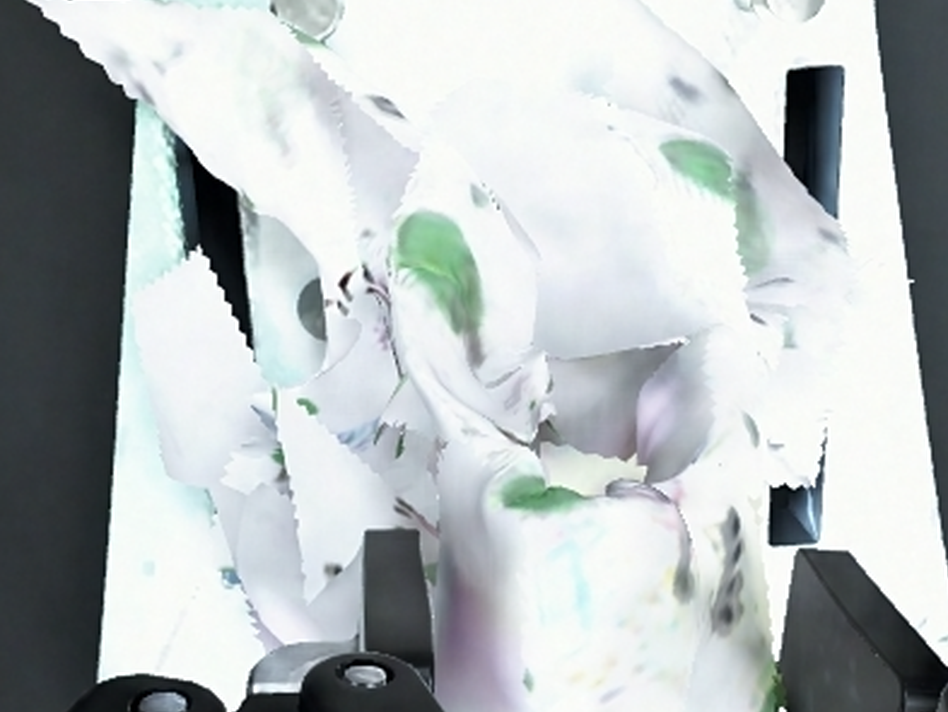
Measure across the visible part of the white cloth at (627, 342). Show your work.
Real size ~ 13.5 cm
Edge pixels: (172, 480), (887, 264)
Apparent size = sqrt((887 - 172)**2 + (480 - 264)**2) = 747 px
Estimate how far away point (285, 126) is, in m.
0.21
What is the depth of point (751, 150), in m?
0.21
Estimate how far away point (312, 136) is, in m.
0.21
